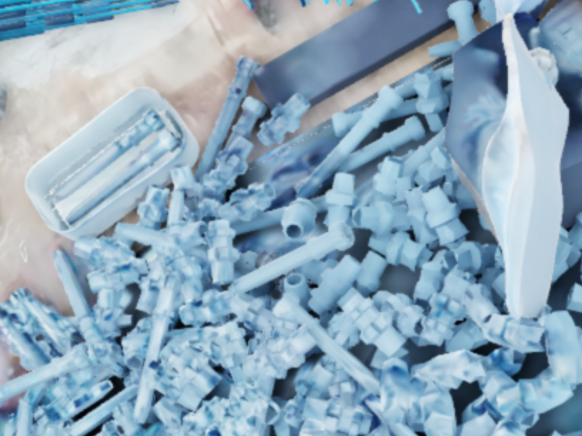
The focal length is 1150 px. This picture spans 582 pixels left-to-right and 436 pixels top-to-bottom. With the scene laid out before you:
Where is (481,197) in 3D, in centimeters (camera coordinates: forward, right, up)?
(71.1, 11.9, 1.3)

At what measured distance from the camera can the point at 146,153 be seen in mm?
833

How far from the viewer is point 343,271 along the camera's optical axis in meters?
0.745

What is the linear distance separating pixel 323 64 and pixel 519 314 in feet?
0.902

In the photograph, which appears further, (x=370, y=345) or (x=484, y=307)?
(x=370, y=345)

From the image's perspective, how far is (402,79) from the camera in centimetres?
83.2

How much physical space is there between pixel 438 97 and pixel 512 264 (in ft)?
0.620

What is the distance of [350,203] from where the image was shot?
30.46 inches

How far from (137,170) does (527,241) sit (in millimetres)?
320

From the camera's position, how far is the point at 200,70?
2.853 feet

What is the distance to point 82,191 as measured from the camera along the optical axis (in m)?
0.849

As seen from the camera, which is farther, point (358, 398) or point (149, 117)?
point (149, 117)

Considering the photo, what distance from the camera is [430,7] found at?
82.0cm

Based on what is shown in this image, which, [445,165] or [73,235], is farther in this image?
[73,235]

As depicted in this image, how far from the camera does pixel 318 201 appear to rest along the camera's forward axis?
0.806 meters

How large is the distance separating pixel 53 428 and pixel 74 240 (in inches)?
5.55

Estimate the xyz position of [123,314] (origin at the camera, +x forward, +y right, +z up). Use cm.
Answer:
(82.4, -11.9, -6.9)
